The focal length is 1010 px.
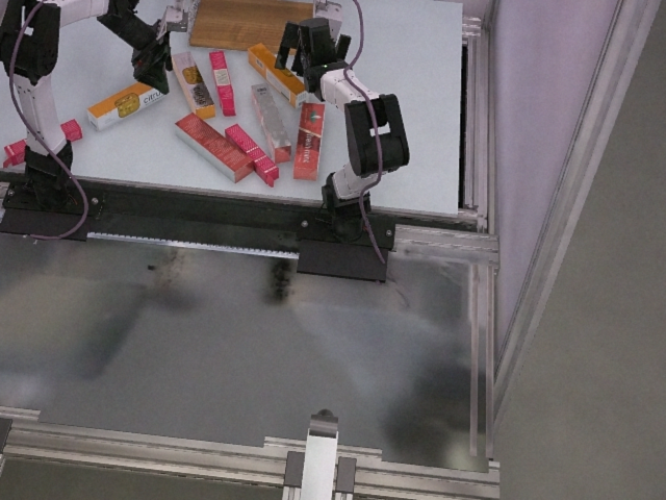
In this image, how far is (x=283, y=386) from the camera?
1.861 m

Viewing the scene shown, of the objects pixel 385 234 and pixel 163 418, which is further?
pixel 385 234

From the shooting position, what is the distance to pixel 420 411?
72.56 inches

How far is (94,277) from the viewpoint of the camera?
1991mm

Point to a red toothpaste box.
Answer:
(206, 139)

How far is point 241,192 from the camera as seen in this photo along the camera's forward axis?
2.156 m

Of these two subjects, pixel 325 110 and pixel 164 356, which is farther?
pixel 325 110

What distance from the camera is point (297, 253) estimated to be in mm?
2045

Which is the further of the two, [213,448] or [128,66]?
[128,66]

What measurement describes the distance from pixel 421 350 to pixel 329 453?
1.670ft

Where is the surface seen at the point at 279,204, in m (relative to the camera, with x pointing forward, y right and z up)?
(2.163, -0.114, 0.097)

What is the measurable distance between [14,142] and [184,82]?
0.397 meters

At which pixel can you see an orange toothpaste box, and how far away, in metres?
(138, 92), 2.265 metres

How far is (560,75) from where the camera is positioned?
1627 millimetres

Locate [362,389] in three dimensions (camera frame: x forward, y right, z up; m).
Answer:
(1.866, 0.055, -0.256)

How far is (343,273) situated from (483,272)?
28.4cm

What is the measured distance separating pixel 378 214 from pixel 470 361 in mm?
418

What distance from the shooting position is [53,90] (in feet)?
7.609

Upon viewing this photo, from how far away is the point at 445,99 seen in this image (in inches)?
92.89
